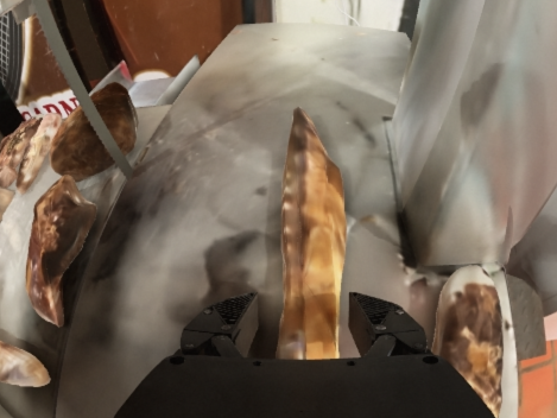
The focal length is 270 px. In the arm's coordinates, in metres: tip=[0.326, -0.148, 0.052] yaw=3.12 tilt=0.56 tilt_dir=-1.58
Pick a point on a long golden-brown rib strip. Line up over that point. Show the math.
Long golden-brown rib strip: pixel (307, 240)
Going straight down, the gripper lands at: (310, 311)
Offset right in the image: about -0.003 m
Offset up in the image: about 0.047 m
Image right, in the arm's axes = (cos(yaw), sin(yaw)) = (cos(3.12), sin(3.12)) = (-1.000, 0.022)
Image up, in the arm's axes = (-sin(yaw), cos(yaw)) = (-0.022, -1.000)
Move = offset right * image right + offset up * image up = -0.003 * (-1.000, 0.022) + 0.047 * (-0.022, -1.000) = (0.002, -0.047) m
Goal = tip + move = (0.326, -0.148) + (0.002, -0.047) = (0.328, -0.195) m
Length of the move = sqrt(0.002^2 + (-0.047)^2) = 0.047 m
Lined up already (within 0.02 m)? 0.047 >= 0.02, so no
